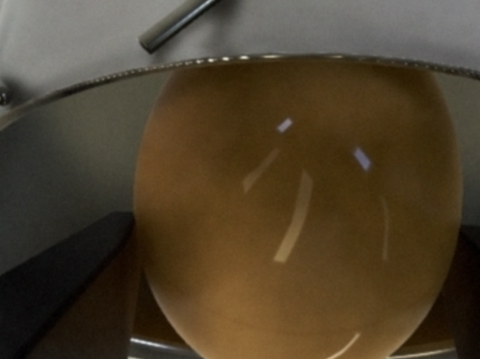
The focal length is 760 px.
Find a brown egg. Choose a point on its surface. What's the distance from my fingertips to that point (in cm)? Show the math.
Where the fingertips would meet: pixel (283, 252), depth ~ 11.1 cm
Brown egg: pixel (312, 244), depth ~ 8.5 cm
Forward = object depth - fingertip depth = 8.5 - 11.1 = -2.6 cm
Right of the fingertips ~ 0.1 cm
Down from the fingertips ~ -0.6 cm
Straight-line distance = sqrt(forward**2 + right**2 + down**2) = sqrt((-2.6)**2 + 0.1**2 + (-0.6)**2) = 2.7 cm
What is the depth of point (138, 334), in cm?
13.6
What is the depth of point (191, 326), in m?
0.099
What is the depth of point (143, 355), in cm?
13.6
